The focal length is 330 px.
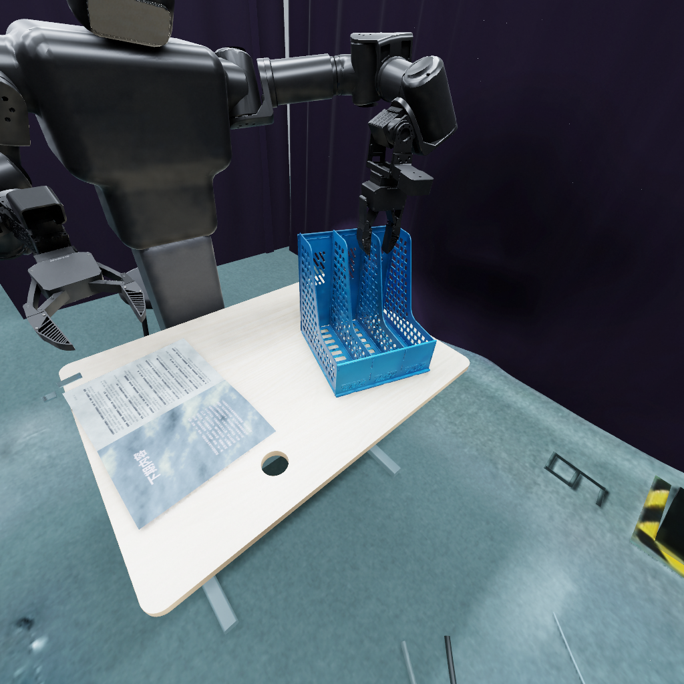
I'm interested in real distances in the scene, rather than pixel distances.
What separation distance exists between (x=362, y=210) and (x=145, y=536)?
0.688m

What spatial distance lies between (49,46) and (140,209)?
270mm

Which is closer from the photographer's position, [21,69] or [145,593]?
[145,593]

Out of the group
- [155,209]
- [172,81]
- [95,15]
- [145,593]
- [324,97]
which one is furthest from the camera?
[324,97]

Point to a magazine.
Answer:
(156, 411)

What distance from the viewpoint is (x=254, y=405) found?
0.702 meters

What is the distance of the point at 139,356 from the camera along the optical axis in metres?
0.794

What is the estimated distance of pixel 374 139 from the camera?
2.150 feet

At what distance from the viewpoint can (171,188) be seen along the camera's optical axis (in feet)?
2.408

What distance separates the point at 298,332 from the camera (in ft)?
2.966

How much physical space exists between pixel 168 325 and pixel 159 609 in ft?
2.233

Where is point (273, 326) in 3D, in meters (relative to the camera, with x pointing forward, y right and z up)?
(0.918, -0.191, 0.042)

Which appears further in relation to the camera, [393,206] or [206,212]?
[206,212]

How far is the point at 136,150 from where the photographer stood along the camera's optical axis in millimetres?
637

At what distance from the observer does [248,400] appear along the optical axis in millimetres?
712

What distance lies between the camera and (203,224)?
830mm

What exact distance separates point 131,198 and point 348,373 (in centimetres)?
58.9

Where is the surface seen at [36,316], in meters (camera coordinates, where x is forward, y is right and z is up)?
(0.459, -0.427, 0.035)
